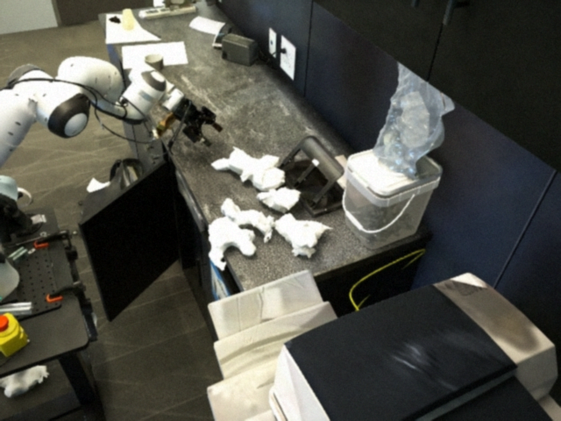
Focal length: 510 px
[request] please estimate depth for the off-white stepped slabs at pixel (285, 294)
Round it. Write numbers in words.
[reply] four feet
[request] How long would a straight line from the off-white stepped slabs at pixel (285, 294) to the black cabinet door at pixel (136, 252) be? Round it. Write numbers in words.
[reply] three feet
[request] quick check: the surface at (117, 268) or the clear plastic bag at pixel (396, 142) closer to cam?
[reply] the clear plastic bag at pixel (396, 142)
